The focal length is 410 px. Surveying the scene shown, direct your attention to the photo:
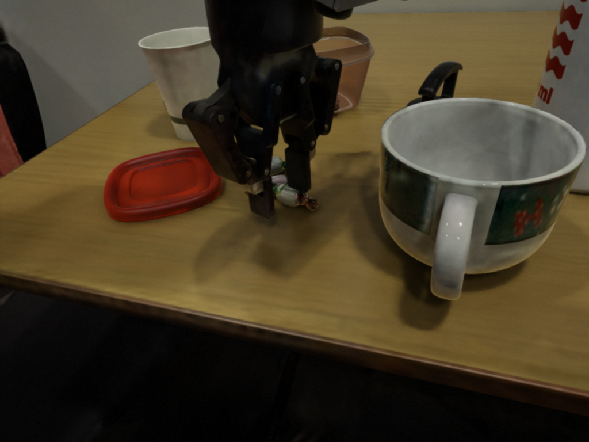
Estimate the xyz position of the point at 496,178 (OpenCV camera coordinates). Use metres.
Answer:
(0.160, -0.033, 0.323)

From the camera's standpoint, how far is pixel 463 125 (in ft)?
1.032

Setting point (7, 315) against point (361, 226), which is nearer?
point (361, 226)

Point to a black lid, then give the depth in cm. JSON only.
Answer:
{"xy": [441, 76], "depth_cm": 42.0}

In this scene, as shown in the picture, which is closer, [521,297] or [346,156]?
[521,297]

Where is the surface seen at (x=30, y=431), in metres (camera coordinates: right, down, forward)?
(-0.309, 0.247, 0.479)

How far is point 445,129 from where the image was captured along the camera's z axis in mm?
318

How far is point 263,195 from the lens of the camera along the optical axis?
32.1 centimetres

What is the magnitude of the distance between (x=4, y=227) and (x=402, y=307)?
0.354m

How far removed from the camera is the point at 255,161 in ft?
0.964

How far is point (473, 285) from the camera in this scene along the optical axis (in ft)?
0.912

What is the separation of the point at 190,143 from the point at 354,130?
0.635 ft

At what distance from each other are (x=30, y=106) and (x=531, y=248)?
805 millimetres

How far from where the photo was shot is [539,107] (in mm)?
346

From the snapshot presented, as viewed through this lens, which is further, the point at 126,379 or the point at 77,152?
the point at 126,379

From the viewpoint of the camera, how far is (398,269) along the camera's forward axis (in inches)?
11.62

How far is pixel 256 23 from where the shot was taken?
0.229 m

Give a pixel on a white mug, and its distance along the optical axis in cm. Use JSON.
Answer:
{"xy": [456, 152], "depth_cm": 32.8}

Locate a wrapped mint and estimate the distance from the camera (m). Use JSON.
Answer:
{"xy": [286, 192], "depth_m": 0.356}

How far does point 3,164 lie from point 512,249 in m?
0.795
